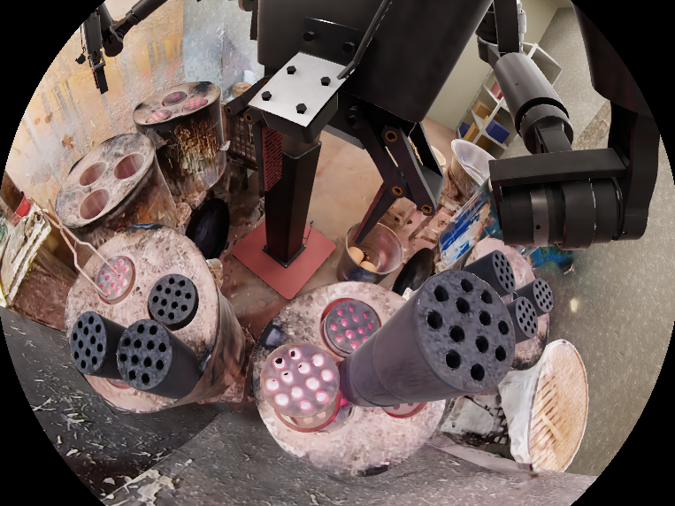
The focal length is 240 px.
Give the depth of the black briquette at x=154, y=371 relative to the camera. Use a full sentence.
Looking through the camera, the black briquette at x=154, y=371 is about 204 millimeters away.
Would you say the drum stove at x=191, y=134 lies more than 300 millimeters from where the camera is?
Yes
What depth would a depth sensor at the camera report for the surface at x=87, y=187? Use a full sentence.
Relative to the camera, the surface at x=87, y=187 sits at a depth of 395 millimeters.
distance the drum stove at x=191, y=134 and the surface at x=410, y=473
Use a full sentence.
In the real scene, the drum stove at x=191, y=134 and the surface at x=410, y=473 are separated by 1296 millimeters, point to point.
Report the depth value at the round tray at x=558, y=387. Use a full sentence.
In this image, the depth of the round tray at x=558, y=387 is roughly 441 millimeters.
